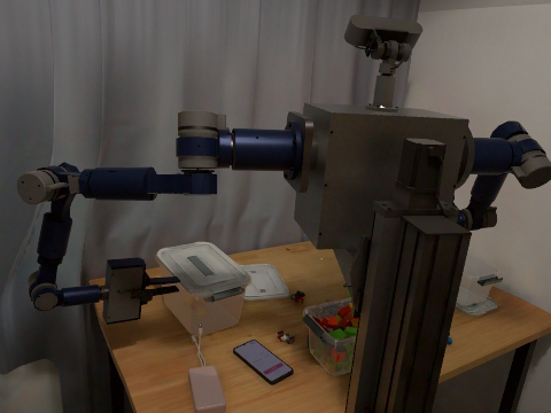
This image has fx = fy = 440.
1. Checking: how far is the box lid @ 202,280 from my camera right now?
1.23 metres
2. How far apart are the surface at 238,80 and the phone @ 266,364 in real space, point to point?
0.96 metres
3. which of the surface at 540,199 and the pink power bank @ 212,394 does the camera see from farther away
The surface at 540,199
4. Given 0.7 metres, is the phone @ 266,364 nearer the camera than that? (yes/no)
No
5. How far away from the viewer does the surface at 332,37 sit?
1.72 metres
6. What depth does the camera see the surface at 327,99 at?
1.80 metres
7. Let me know the depth of the surface at 288,387.
1.08 metres
8. Tell me how far it is between the pink power bank @ 212,394 and the box lid @ 202,280.
0.32 metres
